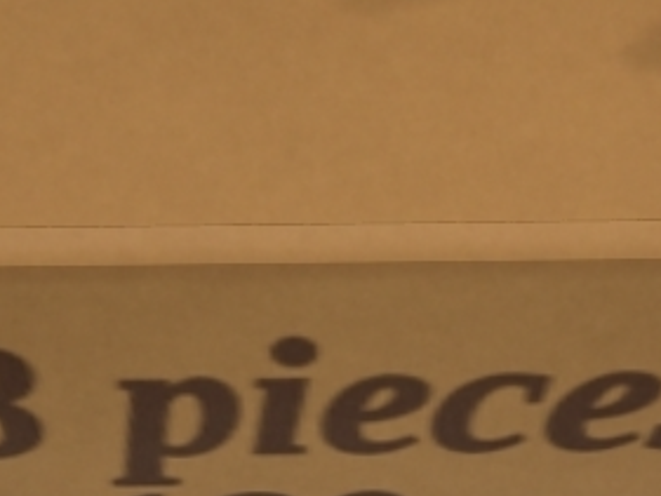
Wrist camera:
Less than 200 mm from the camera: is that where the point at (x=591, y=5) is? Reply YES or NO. YES
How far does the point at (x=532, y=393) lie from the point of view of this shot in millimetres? 93 mm
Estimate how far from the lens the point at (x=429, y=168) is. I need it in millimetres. 83 mm
